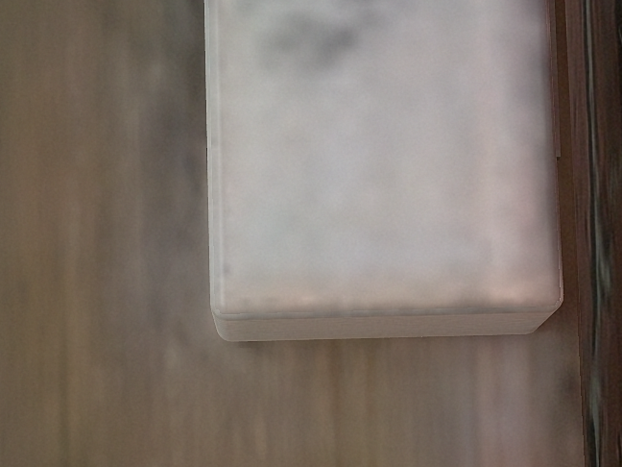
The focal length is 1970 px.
I'd like to know which is nearer the camera: the spot at pixel (614, 231) or the spot at pixel (298, 242).
Should be the spot at pixel (298, 242).
I'd like to know which is nearer the camera: the spot at pixel (504, 4) or the spot at pixel (595, 211).
Should be the spot at pixel (504, 4).
I'd like to know which is nearer the camera: the spot at pixel (587, 434) or the spot at pixel (186, 420).
Should be the spot at pixel (186, 420).
